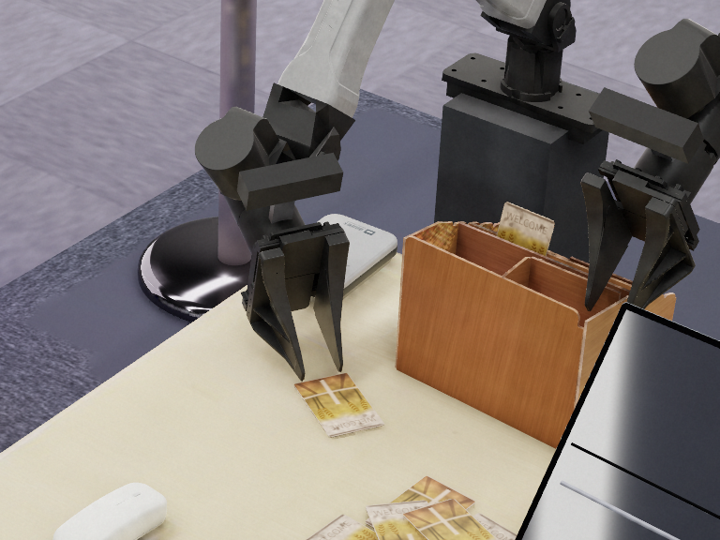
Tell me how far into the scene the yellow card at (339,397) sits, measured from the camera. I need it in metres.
1.86 m
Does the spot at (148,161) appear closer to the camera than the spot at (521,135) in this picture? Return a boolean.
false
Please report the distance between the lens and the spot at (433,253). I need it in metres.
1.82 m
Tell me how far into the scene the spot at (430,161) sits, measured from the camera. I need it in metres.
3.78 m
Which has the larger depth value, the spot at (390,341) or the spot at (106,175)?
the spot at (106,175)
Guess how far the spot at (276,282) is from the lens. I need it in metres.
1.84 m
